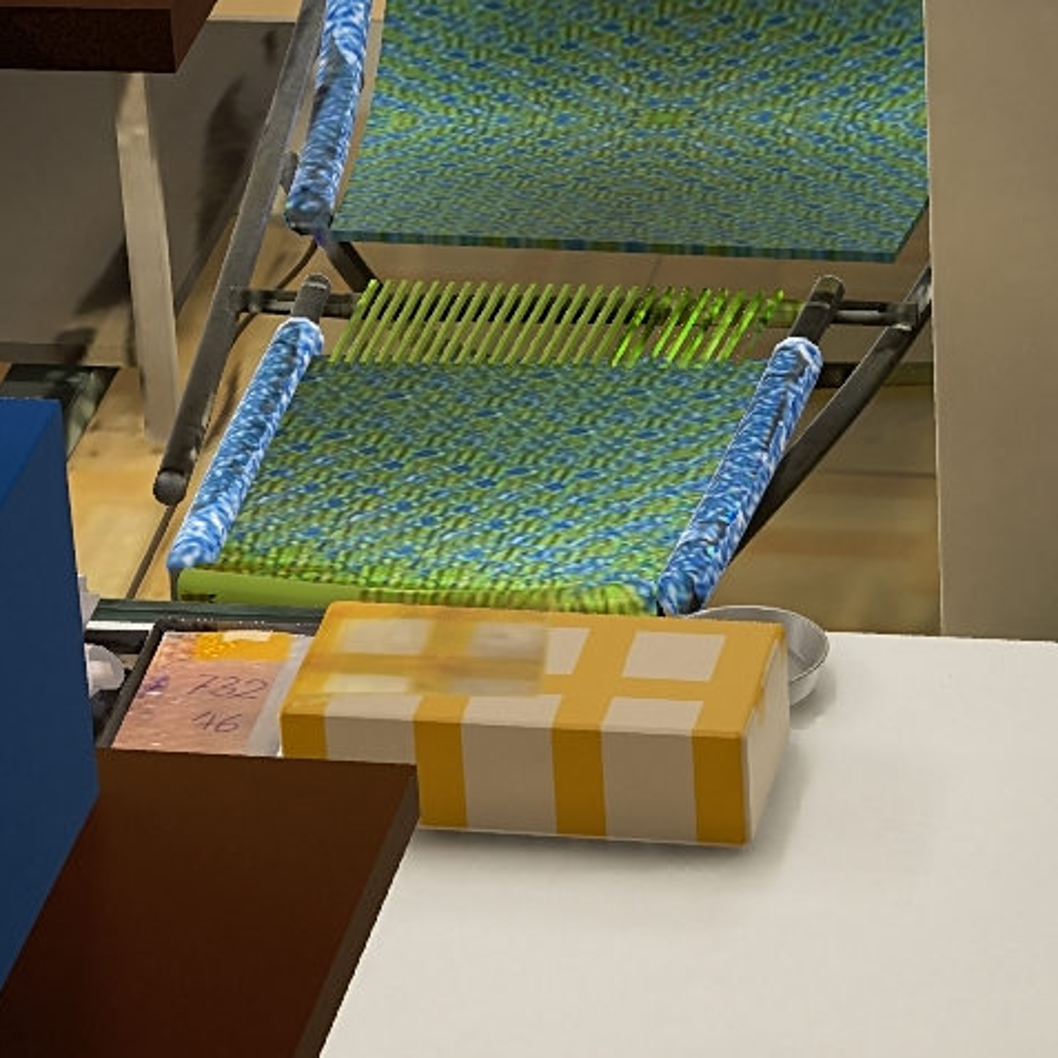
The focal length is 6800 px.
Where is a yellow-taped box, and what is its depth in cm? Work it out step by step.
Position in the image: (504, 726)
Opposite edges: (279, 711), (787, 736)
Size in the image = √((787 − 279)² + (736 − 711)²) = 509 px
Real size ≈ 24.7 cm
Distance = focal length × real size ÷ size in the image = 6800 × 24.7 ÷ 509 = 330.0 cm
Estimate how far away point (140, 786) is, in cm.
209.0
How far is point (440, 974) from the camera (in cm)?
319.1
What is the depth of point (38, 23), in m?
1.800
